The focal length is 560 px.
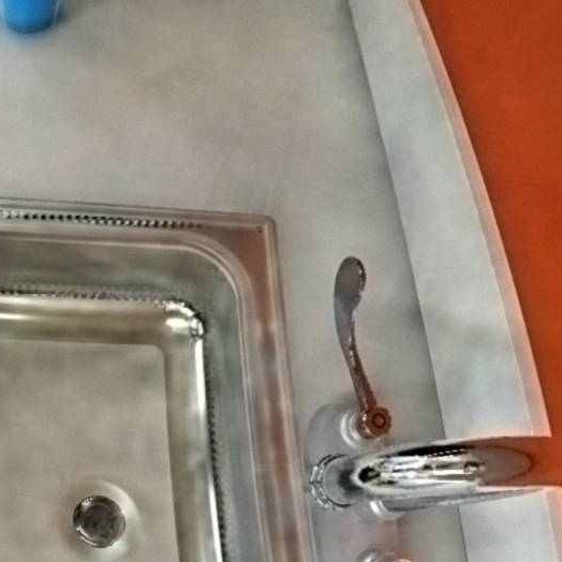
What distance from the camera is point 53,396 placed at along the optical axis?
0.457 meters

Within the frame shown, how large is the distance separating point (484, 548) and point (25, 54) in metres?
0.578

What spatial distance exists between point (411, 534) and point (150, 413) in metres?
0.244

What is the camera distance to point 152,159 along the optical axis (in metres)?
0.453

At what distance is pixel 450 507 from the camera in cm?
40.2

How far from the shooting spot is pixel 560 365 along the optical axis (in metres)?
0.331

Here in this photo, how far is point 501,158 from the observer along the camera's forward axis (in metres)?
0.392

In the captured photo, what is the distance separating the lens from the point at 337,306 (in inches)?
14.52

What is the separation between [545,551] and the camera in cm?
30.7

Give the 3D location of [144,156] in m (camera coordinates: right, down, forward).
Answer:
(-0.117, -0.104, 0.452)

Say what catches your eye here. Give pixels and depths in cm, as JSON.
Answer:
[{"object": "faucet spout", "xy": [500, 475], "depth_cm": 15.9}, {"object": "faucet handle", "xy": [373, 415], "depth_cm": 34.6}]

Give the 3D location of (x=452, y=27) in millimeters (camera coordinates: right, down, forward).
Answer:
(153, -230, 450)

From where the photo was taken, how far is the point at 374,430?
34.2 cm
